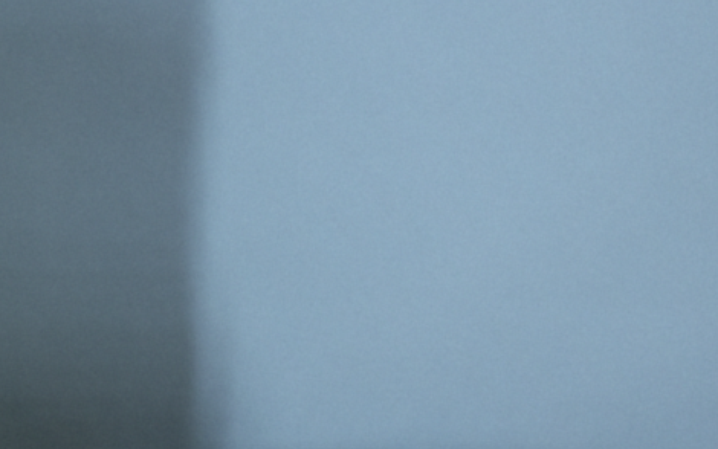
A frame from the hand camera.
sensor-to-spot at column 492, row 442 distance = 9.8cm
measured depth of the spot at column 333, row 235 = 9.0cm
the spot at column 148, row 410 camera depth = 9.7cm
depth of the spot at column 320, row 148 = 8.7cm
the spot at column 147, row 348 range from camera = 9.5cm
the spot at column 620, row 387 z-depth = 9.6cm
